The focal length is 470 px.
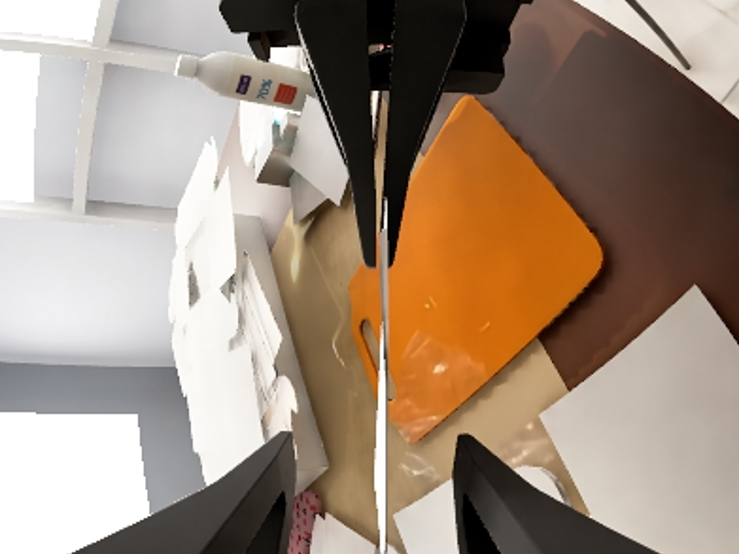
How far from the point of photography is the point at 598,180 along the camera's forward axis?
237mm

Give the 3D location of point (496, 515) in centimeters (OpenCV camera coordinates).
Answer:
(2.1, 4.0, 7.0)

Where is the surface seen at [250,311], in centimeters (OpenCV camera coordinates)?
(-11.4, 3.3, 44.5)

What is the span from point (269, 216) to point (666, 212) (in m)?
0.556

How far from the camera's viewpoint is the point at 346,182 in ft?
1.505

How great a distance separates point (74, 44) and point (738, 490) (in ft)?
6.226

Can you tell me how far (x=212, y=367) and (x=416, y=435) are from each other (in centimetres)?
28.5

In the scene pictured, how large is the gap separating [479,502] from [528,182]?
231 mm

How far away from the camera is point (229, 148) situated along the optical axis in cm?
91.4

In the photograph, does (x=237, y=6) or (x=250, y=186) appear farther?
(x=250, y=186)

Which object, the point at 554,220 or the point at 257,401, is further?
the point at 257,401

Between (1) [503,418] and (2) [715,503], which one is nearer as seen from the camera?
(2) [715,503]

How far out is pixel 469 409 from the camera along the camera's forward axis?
31.2 cm

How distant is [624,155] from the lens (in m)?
0.222

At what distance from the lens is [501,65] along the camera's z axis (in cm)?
16.2

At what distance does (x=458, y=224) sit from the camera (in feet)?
1.075

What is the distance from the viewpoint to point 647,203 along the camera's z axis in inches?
8.31
